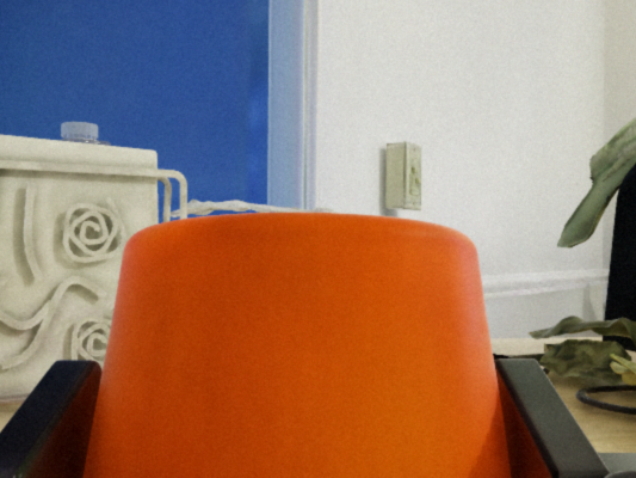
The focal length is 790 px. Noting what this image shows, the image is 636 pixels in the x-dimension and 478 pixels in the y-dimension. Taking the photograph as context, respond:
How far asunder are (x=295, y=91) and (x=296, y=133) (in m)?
0.066

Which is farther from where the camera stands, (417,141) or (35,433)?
(417,141)

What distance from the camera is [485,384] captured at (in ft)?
0.365

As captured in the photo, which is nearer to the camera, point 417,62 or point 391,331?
point 391,331

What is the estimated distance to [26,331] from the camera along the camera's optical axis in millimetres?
497

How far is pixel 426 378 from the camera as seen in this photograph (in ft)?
0.335

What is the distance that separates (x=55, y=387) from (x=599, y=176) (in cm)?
66.9

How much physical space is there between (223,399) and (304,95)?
1157mm

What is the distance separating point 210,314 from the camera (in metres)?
0.101

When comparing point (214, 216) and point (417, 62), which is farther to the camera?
point (417, 62)

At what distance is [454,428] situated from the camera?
10.3 cm

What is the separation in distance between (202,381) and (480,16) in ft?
6.116

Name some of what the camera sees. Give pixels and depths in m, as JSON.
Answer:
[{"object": "black power cord", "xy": [585, 392], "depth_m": 0.520}]

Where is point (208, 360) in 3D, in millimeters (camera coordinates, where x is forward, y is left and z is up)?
(100, 14, -15)

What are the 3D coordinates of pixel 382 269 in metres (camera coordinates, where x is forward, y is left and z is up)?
(0.103, -0.008, -0.004)

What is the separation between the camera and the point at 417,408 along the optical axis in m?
0.100

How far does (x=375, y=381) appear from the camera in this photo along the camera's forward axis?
9.9 centimetres

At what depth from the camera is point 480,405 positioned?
10.8cm
